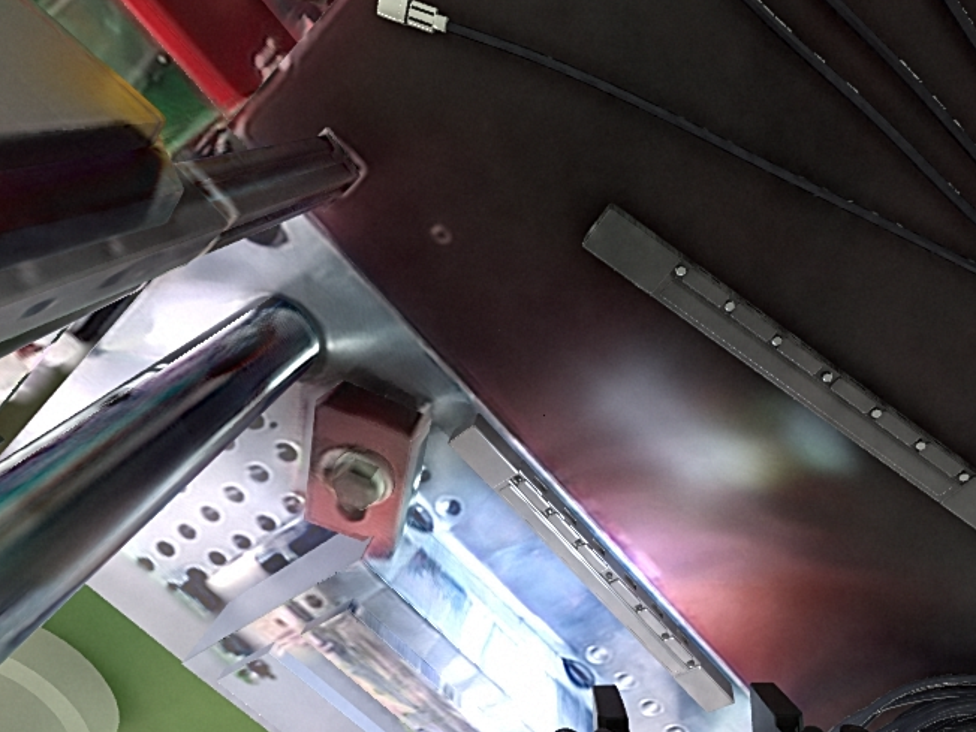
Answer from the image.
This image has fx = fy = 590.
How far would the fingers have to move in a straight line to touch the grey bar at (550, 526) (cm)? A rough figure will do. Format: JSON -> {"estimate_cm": 13}
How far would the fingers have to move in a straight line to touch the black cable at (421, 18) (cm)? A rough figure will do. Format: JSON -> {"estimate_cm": 24}
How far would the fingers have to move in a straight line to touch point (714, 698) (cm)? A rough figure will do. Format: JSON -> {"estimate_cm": 18}
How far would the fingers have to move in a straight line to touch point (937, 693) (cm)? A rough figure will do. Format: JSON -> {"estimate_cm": 20}
